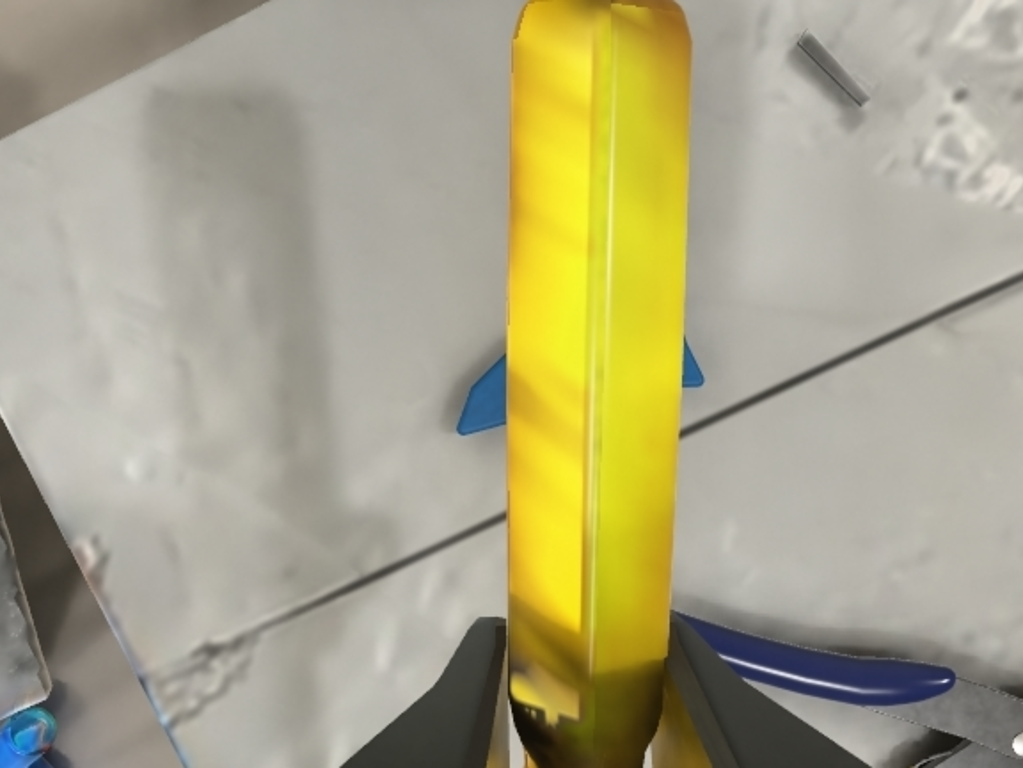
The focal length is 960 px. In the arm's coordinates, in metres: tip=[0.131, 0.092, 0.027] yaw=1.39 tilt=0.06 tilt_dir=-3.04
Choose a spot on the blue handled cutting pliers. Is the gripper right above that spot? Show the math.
Blue handled cutting pliers: at (945, 699)
Spot straight below the gripper: (571, 597)
Offset right in the image: about 0.080 m
Offset up in the image: about -0.022 m
Image right, in the arm's axes = (cos(yaw), sin(yaw)) = (cos(1.39), sin(1.39)) = (0.180, 0.984)
Image up, in the arm's axes = (-sin(yaw), cos(yaw)) = (-0.984, 0.180)
Move = offset right * image right + offset up * image up = 0.080 * (0.180, 0.984) + (-0.022) * (-0.984, 0.180) = (0.036, 0.075) m
Target = tip + move = (0.131, 0.092) + (0.036, 0.075) = (0.167, 0.167) m
Length of the move = sqrt(0.036^2 + 0.075^2) = 0.083 m
Lined up (within 0.02 m)? 0.083 >= 0.02, so no
